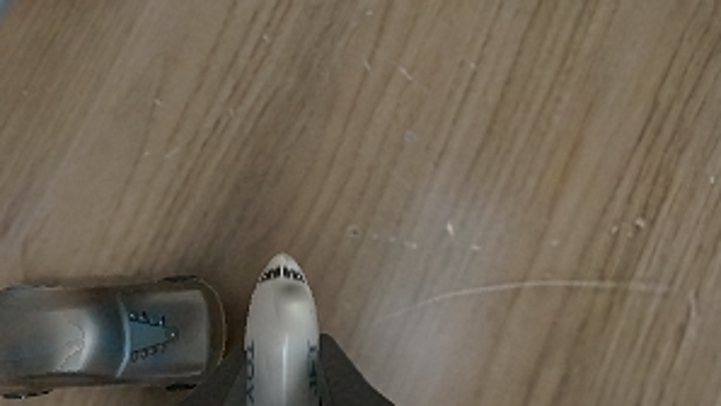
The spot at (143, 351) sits 16 cm from the camera.
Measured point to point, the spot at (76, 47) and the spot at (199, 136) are 7 cm apart.
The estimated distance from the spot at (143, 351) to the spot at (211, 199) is 6 cm.
